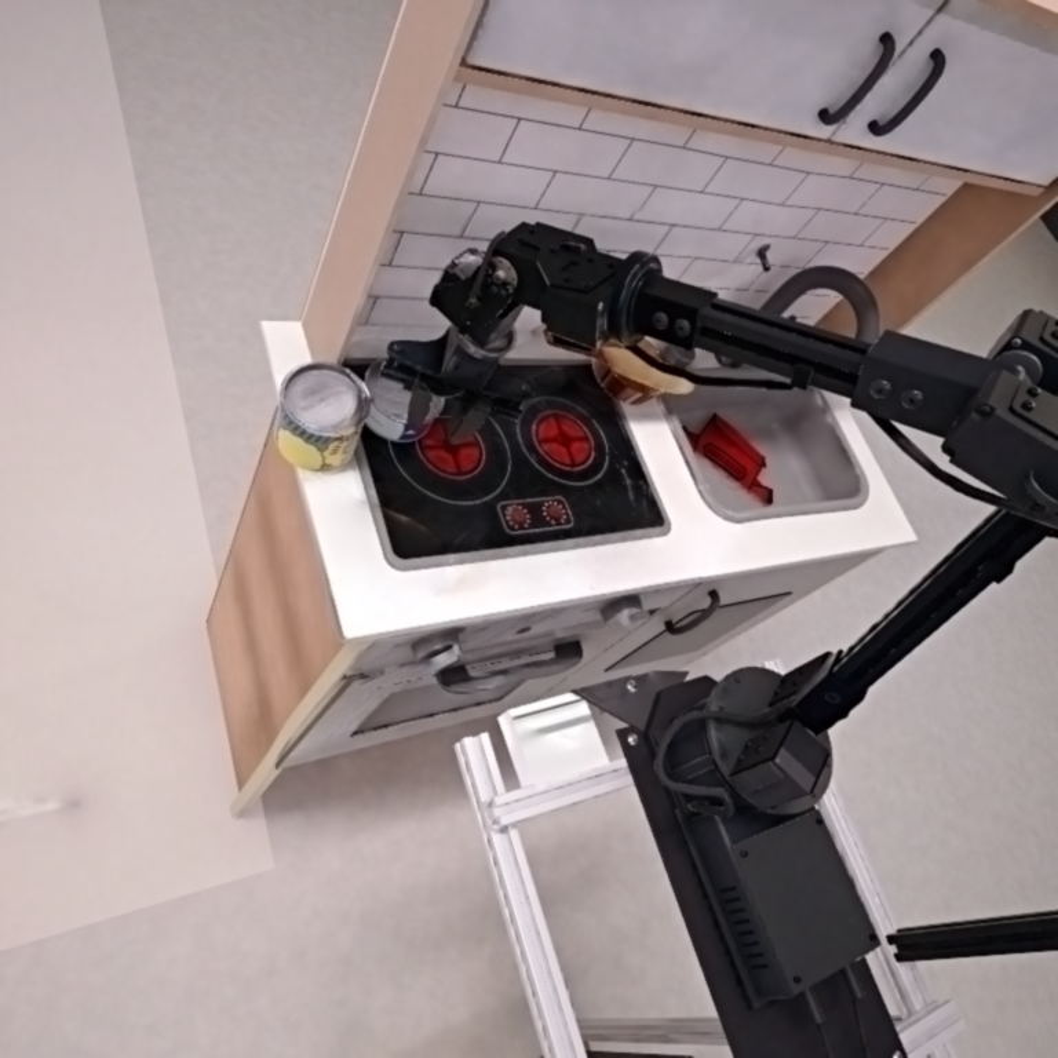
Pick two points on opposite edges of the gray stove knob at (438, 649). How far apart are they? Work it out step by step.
Actual size ≈ 3.9 cm
Edges: (416, 661), (460, 639)
Size in the image = √((460 - 416)² + (661 - 639)²) = 49 px
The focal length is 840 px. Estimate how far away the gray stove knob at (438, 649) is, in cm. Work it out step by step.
Distance = focal length · actual size / size in the image = 840 · 3.9 / 49 = 66.9 cm
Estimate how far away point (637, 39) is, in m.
0.477
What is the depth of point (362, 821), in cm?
120.0
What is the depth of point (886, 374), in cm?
37.4
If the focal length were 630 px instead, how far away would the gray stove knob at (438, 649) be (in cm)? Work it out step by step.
Distance = focal length · actual size / size in the image = 630 · 3.9 / 49 = 50.1 cm
